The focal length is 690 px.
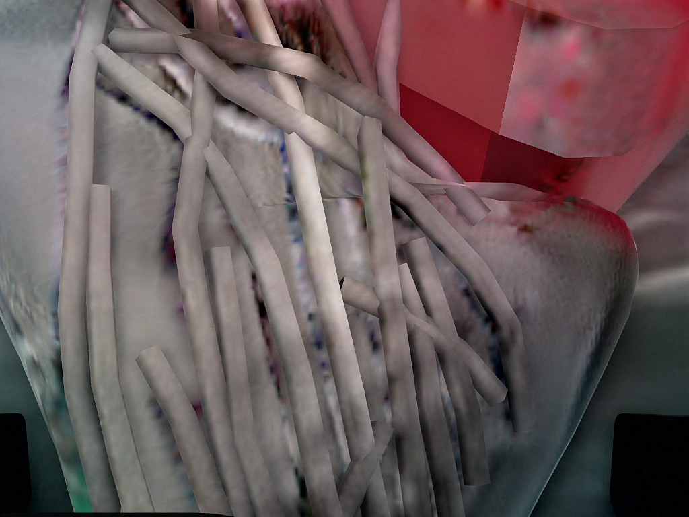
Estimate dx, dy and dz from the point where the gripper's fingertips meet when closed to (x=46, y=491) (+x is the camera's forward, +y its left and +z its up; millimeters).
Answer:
(2, 42, -6)

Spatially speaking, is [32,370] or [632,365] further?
[632,365]

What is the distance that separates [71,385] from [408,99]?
62mm

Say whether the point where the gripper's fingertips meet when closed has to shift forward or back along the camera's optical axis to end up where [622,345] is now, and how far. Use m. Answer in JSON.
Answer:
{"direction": "forward", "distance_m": 0.020}

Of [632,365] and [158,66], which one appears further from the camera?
[632,365]

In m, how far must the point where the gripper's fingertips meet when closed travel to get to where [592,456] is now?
0.044

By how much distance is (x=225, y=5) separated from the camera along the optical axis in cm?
9.8

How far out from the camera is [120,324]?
0.089m

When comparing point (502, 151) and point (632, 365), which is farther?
point (632, 365)

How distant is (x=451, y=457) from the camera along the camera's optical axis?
87 millimetres

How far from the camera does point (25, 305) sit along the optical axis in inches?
3.59

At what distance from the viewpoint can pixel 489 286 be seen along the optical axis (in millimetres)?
93

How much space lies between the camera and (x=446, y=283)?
0.095 meters

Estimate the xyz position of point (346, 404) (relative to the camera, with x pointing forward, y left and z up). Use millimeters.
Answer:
(84, 0, -18)

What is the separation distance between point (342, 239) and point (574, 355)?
1.59 inches

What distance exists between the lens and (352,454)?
8.3 centimetres

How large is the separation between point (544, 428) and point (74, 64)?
0.272 ft

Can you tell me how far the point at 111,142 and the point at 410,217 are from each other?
0.042m

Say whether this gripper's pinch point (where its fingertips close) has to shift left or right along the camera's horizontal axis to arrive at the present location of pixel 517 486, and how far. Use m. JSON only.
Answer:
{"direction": "right", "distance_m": 0.028}

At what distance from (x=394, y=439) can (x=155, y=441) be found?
0.030m

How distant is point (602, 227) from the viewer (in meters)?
0.107

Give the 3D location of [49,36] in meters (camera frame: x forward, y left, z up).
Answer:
(0.099, 0.042, 0.032)

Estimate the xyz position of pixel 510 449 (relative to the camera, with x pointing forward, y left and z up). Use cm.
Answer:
(9.6, -2.3, -2.7)

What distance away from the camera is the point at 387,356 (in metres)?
0.088

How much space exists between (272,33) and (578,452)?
0.080 m
